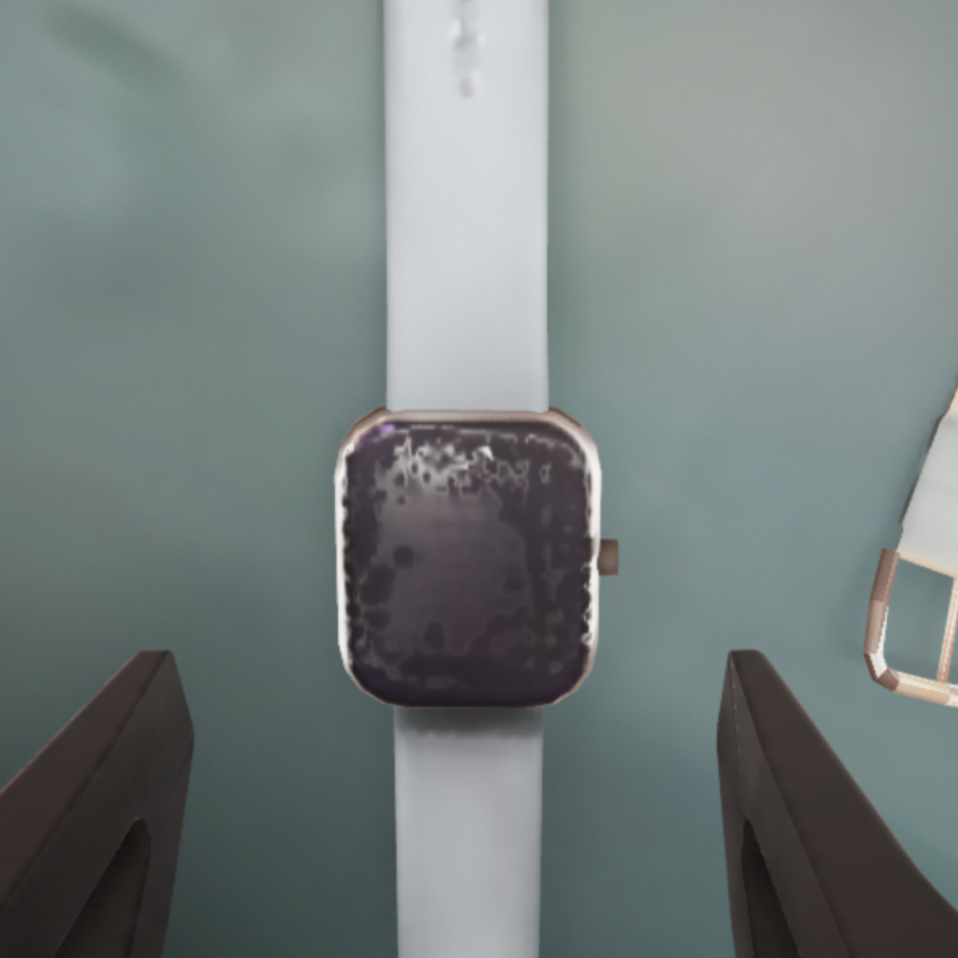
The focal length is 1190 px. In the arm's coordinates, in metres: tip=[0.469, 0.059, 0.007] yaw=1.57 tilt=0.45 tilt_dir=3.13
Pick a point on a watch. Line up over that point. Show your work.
Watch: pixel (449, 614)
Going straight down, the gripper lands at: (471, 553)
Error right in the picture ≈ -0.003 m
Error up in the picture ≈ -0.008 m
Picture right, in the arm's axes = (cos(yaw), sin(yaw)) = (cos(1.57), sin(1.57)) = (0.001, 1.000)
Picture up, in the arm's axes = (-sin(yaw), cos(yaw)) = (-1.000, 0.001)
Move = error right * picture right + error up * picture up = -0.003 * (0.001, 1.000) + (-0.008) * (-1.000, 0.001) = (0.008, -0.003) m
Goal = tip + move = (0.469, 0.059) + (0.008, -0.003) = (0.477, 0.056) m
Distance to move = sqrt(0.008^2 + (-0.003)^2) = 0.009 m
Lined up before the move (within 0.02 m)? 0.009 < 0.02, so yes
